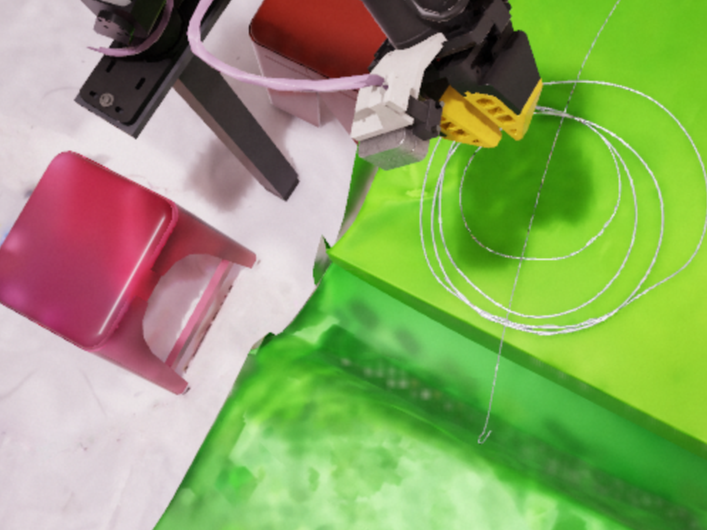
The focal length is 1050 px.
Give me the range from the camera to the pinkish-red plastic stool located at (x=100, y=252). Tell me briefly.
Answer: Maybe 1.35 metres.
Measure how far the spot at pixel (x=97, y=247) and the spot at pixel (x=509, y=471) are from each other. Tell me briefly.
Answer: Somewhere around 0.66 metres.
Which is nearer to us in this shot, the spot at pixel (x=344, y=250) or the spot at pixel (x=97, y=247)? Tell me briefly.
Answer: It's the spot at pixel (x=344, y=250).
For this image, determine the depth of the spot at pixel (x=509, y=471). Tell me briefly.
Answer: Estimated at 0.95 metres.
From the camera, how far is the spot at pixel (x=259, y=486)? Tell me briefly.
Answer: Roughly 0.98 metres from the viewpoint.
